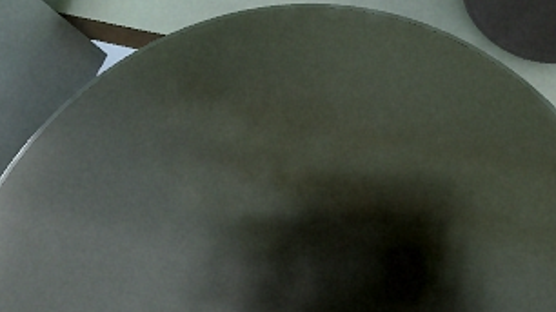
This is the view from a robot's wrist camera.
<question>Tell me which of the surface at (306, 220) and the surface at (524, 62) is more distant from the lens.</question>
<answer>The surface at (524, 62).</answer>
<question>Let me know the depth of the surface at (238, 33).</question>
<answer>5 cm.</answer>
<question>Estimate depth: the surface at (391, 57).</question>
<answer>4 cm.</answer>
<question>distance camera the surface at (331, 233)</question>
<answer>4 cm.</answer>
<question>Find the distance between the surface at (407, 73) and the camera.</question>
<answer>4 cm.</answer>
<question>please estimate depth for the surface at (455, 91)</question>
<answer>4 cm.</answer>
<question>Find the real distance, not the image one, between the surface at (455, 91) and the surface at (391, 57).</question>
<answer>1 cm.</answer>
